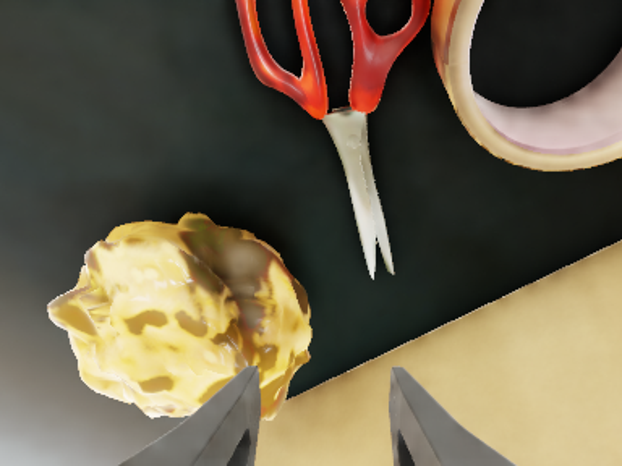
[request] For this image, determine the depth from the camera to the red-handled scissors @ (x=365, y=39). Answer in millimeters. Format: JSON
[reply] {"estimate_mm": 168}
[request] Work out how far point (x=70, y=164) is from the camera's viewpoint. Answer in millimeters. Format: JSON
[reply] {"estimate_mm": 229}
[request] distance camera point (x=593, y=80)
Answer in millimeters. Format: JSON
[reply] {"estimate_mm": 173}
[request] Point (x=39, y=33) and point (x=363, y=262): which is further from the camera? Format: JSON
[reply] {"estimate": "point (x=363, y=262)"}
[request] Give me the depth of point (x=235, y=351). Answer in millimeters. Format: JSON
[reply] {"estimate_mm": 194}
